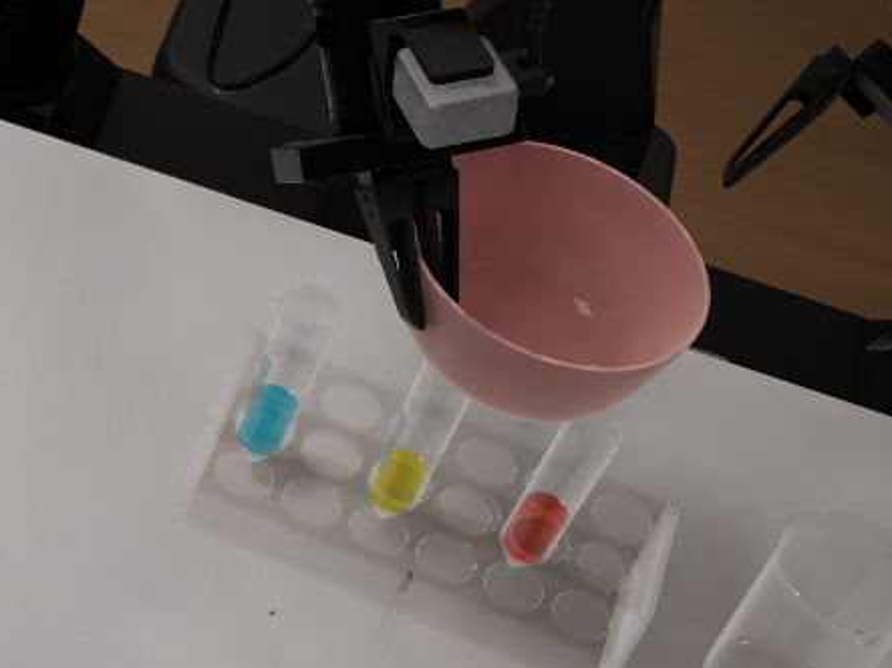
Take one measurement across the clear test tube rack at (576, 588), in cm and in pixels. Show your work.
True span ≈ 23.9 cm
Edge pixels: (205, 420), (656, 608)
Apparent span = √((656 − 205)² + (608 − 420)²) = 489 px
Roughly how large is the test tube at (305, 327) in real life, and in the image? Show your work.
True span ≈ 5.8 cm
Edge pixels: (282, 396), (319, 288)
Apparent span = √((319 − 282)² + (396 − 288)²) = 114 px
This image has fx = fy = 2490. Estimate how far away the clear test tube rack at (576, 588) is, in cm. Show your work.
Distance from the camera = focal length × true span / apparent span = 2490 × 23.9 / 489 = 121.7 cm
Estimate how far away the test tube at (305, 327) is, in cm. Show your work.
Distance from the camera = focal length × true span / apparent span = 2490 × 5.8 / 114 = 126.7 cm
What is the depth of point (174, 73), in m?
2.249
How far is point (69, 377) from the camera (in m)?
1.323
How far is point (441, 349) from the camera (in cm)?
113.4
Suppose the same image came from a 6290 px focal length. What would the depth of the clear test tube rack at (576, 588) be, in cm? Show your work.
Distance from the camera = focal length × true span / apparent span = 6290 × 23.9 / 489 = 307.4 cm
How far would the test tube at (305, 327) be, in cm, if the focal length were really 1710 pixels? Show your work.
Distance from the camera = focal length × true span / apparent span = 1710 × 5.8 / 114 = 87.0 cm
